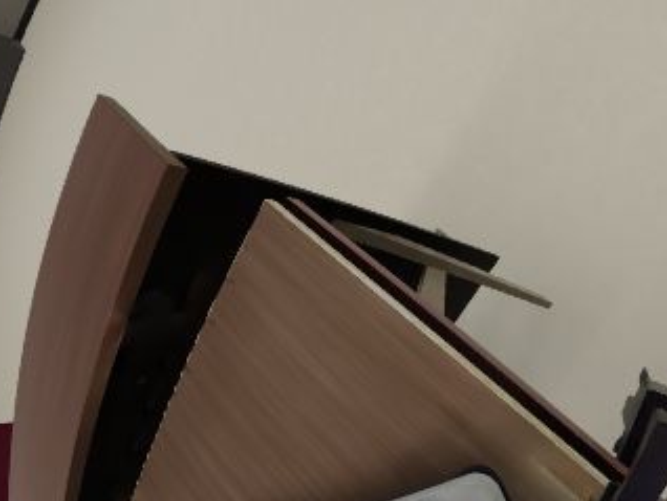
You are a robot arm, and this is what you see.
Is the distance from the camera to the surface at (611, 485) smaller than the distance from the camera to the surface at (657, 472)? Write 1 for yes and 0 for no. 0
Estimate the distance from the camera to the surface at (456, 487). 166 millimetres
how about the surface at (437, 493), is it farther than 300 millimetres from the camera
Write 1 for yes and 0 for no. 0
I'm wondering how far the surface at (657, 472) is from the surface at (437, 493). 103 millimetres
